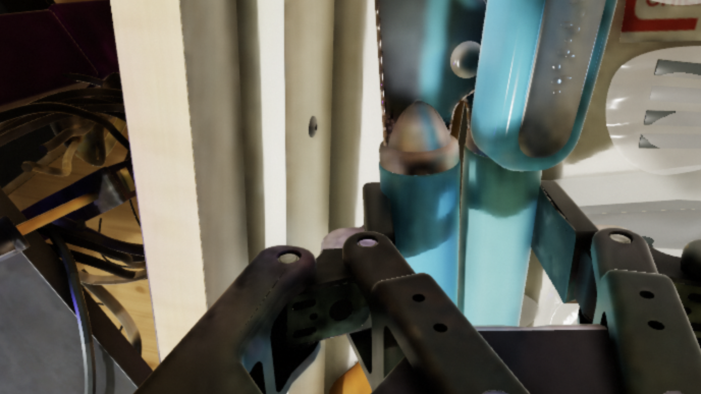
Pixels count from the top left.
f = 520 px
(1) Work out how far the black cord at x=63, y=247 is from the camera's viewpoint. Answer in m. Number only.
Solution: 0.288
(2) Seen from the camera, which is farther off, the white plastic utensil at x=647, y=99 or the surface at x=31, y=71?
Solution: surface at x=31, y=71
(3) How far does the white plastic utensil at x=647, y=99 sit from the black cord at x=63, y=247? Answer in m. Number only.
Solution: 0.288
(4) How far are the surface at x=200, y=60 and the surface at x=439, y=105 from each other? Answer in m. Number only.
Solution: 0.066
